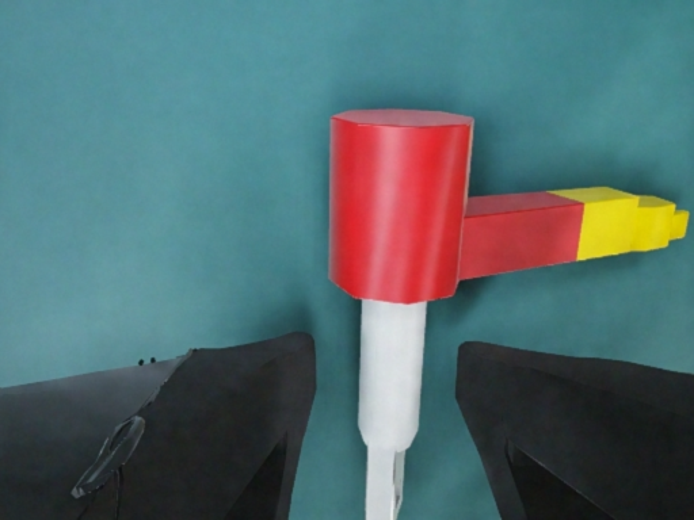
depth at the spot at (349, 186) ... 8.7 cm
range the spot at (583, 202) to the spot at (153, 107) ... 6.8 cm
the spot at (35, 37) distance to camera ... 8.3 cm
